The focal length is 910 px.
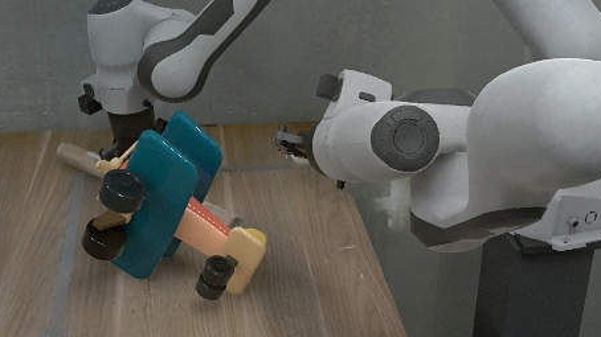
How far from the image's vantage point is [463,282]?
2.17 m

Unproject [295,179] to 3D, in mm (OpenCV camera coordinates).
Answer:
(-8, 20, 1683)

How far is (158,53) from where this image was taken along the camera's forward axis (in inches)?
52.65

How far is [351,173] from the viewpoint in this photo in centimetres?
102.4

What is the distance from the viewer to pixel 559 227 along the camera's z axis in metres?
1.46

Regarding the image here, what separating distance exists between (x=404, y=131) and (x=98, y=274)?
2.089 feet

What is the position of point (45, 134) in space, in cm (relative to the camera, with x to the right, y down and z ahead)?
(-51.2, -6.9, 185.7)

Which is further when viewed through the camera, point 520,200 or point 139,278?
point 139,278

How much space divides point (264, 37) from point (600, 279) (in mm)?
1042

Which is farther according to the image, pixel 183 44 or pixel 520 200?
pixel 183 44

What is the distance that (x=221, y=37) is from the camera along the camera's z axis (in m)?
1.34

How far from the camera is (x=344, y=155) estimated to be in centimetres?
98.6

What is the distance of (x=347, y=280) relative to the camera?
1364 mm

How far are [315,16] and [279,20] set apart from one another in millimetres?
73

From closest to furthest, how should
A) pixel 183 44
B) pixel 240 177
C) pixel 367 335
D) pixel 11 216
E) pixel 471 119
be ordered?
pixel 471 119, pixel 367 335, pixel 183 44, pixel 11 216, pixel 240 177

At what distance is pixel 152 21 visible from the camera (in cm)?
141.6

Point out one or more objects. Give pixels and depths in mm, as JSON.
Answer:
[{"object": "toy airplane", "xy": [171, 165], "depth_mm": 1234}]

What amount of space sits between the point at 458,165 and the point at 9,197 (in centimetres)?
91.7
